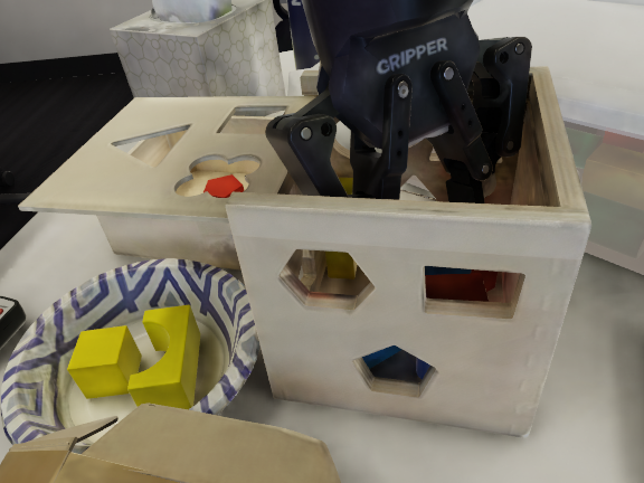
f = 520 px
the wooden shape sorter cube seen at x=309, y=314 camera range	25 centimetres.
the yellow cube seen at x=113, y=349 camera range	30 centimetres.
the yellow block seen at x=173, y=371 camera range	29 centimetres.
the point at x=95, y=270 camera range	41 centimetres.
the point at x=347, y=179 camera range	35 centimetres.
the point at x=145, y=207 camera range	24 centimetres.
the wooden shape sorter cube seen at x=309, y=314–the yellow block seen at x=173, y=371 distance	9 centimetres.
